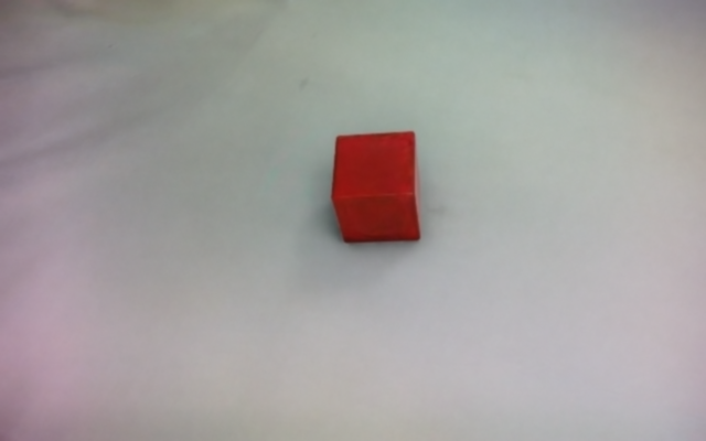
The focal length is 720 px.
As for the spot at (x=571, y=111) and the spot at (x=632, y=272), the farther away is the spot at (x=571, y=111).
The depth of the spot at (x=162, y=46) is 605 millimeters.
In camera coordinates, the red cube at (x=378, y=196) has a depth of 421 millimeters.
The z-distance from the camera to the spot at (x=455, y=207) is 469 millimeters.
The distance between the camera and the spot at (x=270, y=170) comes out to 511 millimeters.
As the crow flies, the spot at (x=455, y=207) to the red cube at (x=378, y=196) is 71 millimeters.
